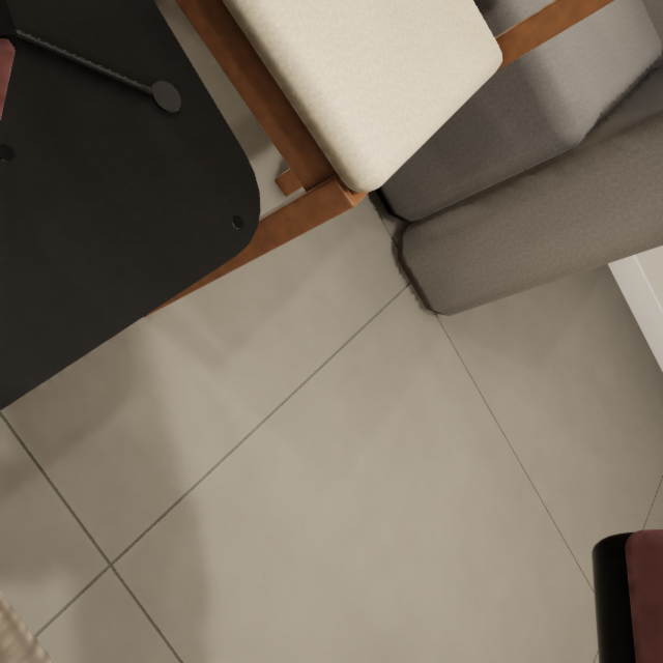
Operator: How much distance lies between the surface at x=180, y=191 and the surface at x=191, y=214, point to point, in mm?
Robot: 22
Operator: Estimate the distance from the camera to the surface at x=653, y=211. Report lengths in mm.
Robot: 1102
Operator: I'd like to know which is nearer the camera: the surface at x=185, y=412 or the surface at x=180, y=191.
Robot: surface at x=180, y=191
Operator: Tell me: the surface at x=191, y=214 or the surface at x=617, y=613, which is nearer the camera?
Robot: surface at x=617, y=613
